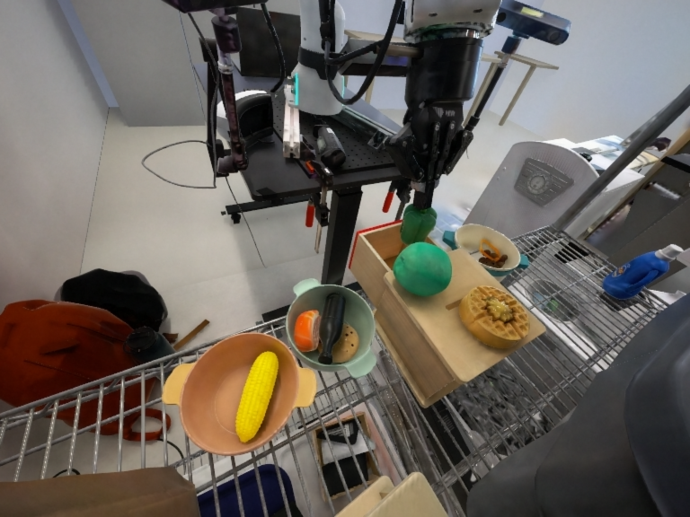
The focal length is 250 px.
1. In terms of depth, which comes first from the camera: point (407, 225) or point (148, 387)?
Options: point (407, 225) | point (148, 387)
point (407, 225)
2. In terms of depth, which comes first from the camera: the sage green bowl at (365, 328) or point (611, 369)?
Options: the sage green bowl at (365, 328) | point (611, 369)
point (611, 369)
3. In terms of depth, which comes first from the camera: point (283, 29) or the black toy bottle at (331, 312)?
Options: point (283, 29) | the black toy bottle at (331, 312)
the black toy bottle at (331, 312)
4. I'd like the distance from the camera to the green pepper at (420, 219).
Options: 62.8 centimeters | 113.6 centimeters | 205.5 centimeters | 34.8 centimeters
34.8 centimeters
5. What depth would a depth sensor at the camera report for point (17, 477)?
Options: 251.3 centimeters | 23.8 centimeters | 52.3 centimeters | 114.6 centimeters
23.8 centimeters
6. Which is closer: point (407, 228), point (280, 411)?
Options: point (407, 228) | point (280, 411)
point (280, 411)
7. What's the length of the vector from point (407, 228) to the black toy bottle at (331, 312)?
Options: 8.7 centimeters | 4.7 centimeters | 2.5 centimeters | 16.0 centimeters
16.0 centimeters
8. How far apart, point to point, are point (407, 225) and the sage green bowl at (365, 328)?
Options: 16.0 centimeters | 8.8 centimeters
16.0 centimeters
